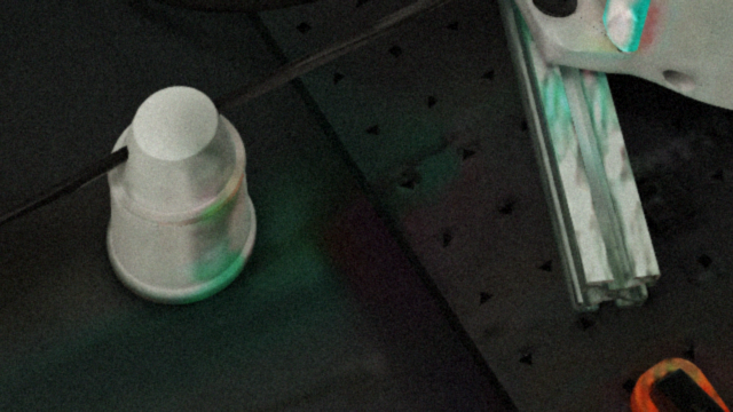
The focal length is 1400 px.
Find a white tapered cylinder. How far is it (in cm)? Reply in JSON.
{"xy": [195, 247], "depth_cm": 45.5}
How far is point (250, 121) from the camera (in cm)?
51.9
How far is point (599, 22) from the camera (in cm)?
49.0
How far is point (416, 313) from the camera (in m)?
0.49
